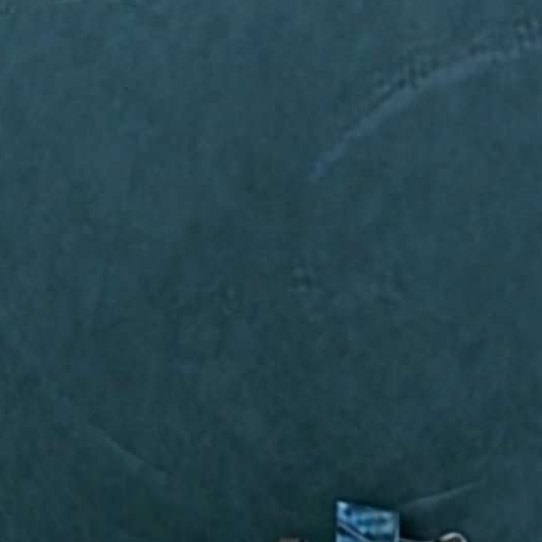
### Estimate how far point (227, 532) lies from point (488, 447) in the physical scene.
8.5 centimetres

### Estimate depth: point (106, 314).
18.5 centimetres

### How far is it from point (318, 39) over to point (210, 140)?
4.3 centimetres

### How far into the scene is point (210, 140), counting from the camera?
17.4 centimetres

